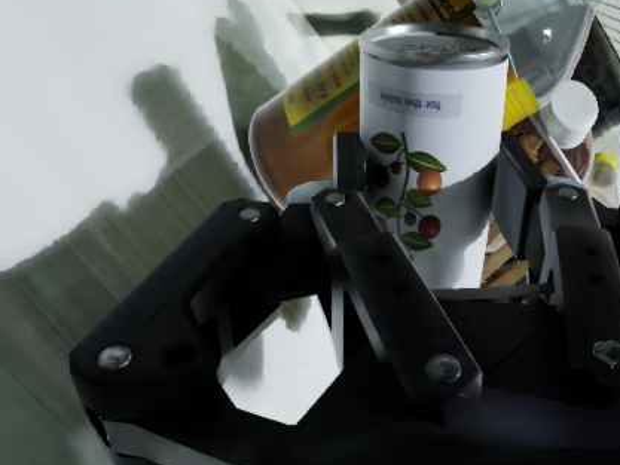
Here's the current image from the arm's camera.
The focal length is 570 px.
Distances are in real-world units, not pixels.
Euclidean point (110, 135)–point (231, 54)	0.142 m
deeper object, point (506, 184) vs point (347, 25)	Point (347, 25)
straight-line distance point (165, 239) to point (506, 184)	0.098 m
point (592, 27) distance from viewpoint	0.788 m
nearest pick (point (165, 239), point (231, 54))	Point (165, 239)
point (592, 27) / point (460, 155) distance	0.820 m
point (110, 135) depth	0.169 m
point (460, 155) depth value	0.141 m
